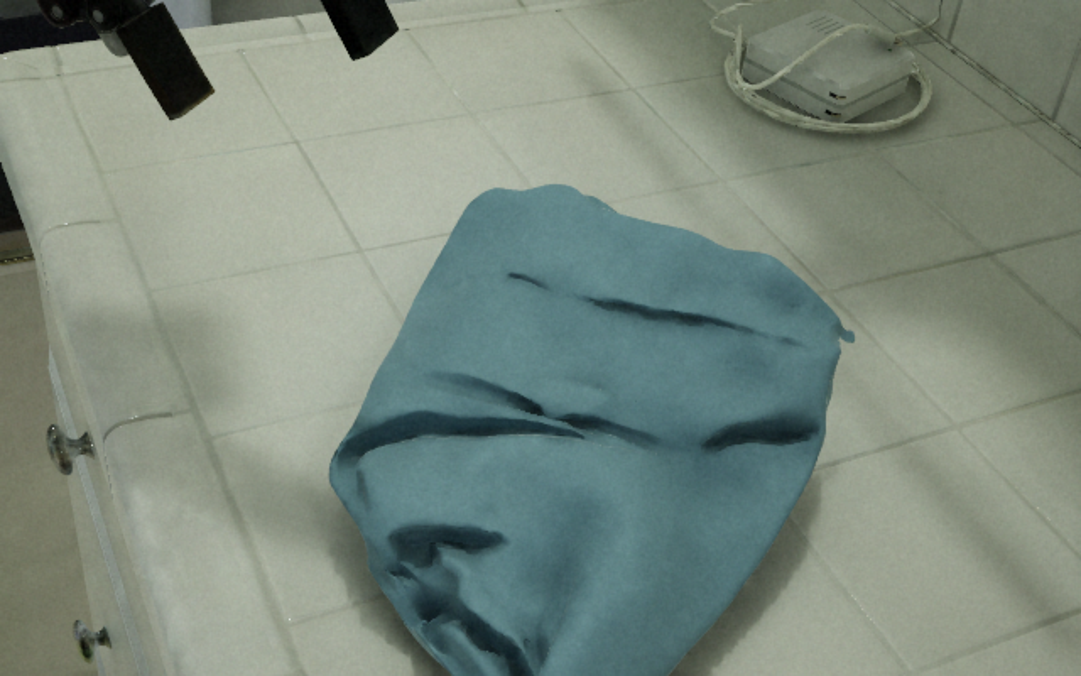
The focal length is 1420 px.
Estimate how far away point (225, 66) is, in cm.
87.9
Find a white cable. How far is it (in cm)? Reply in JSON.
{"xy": [874, 31], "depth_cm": 90.7}
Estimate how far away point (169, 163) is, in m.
0.794
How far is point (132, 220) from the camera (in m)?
0.748
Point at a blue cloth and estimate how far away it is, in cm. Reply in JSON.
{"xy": [595, 460], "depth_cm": 54.2}
